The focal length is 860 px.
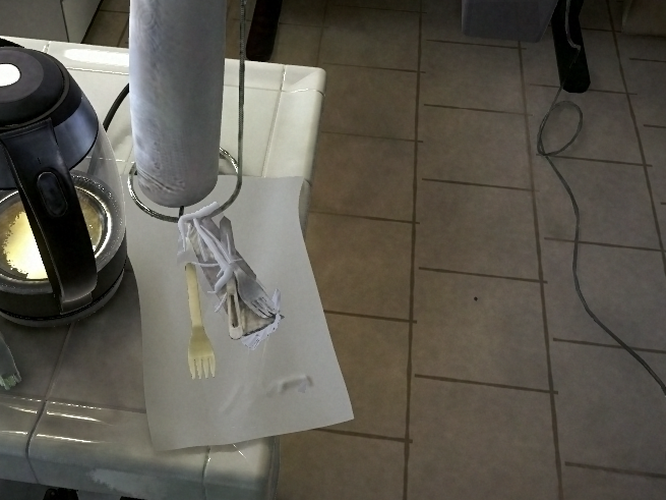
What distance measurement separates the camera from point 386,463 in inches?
69.63

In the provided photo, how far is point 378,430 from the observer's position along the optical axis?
1.816 m

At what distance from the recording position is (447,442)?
5.943ft

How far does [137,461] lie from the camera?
72.5cm

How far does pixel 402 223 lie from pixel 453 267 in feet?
0.588

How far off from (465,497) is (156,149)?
114.3cm

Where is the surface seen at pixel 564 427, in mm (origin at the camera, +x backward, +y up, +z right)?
(-1858, -370, 483)

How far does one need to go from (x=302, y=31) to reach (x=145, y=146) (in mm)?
1921

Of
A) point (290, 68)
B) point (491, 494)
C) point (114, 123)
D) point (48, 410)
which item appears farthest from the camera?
point (491, 494)

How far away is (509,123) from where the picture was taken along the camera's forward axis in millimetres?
2474

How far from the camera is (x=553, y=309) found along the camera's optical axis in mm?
2058

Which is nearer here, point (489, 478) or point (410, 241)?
point (489, 478)

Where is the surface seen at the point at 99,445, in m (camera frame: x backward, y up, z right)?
(-0.730, -0.168, -0.201)

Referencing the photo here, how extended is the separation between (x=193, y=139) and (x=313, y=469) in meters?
1.056

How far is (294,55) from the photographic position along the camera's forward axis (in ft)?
8.575

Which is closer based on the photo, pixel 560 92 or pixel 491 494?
pixel 491 494

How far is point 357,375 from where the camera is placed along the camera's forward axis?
189.8cm
